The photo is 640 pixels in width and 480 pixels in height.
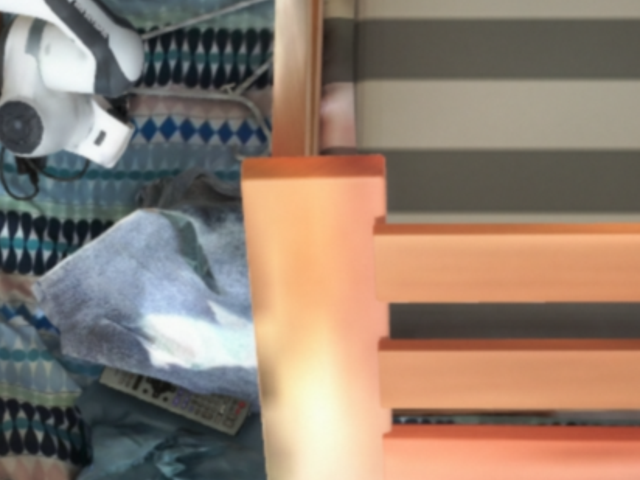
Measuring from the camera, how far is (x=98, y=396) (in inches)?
178.67

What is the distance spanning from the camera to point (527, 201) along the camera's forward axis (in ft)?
11.854

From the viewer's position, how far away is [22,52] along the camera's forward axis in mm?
4482

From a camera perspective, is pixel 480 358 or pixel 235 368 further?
pixel 235 368

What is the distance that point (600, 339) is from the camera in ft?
11.332

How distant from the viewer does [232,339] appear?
14.681ft

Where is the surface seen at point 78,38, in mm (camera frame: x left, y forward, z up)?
(294, 4394, 246)

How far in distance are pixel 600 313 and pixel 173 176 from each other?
4.156ft

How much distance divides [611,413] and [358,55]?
1.478 feet

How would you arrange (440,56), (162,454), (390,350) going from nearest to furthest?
(390,350), (440,56), (162,454)

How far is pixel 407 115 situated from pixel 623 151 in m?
0.222

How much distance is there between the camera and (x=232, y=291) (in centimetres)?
447.7

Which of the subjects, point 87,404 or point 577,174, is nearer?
point 577,174

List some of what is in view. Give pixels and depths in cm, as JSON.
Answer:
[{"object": "remote control", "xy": [233, 413], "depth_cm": 450.5}]

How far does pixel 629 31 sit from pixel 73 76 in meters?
0.976

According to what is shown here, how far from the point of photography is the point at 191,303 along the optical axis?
4.474 m

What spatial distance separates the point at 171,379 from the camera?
450.0cm

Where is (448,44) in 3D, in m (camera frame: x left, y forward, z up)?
(-0.132, 3.719, 0.201)
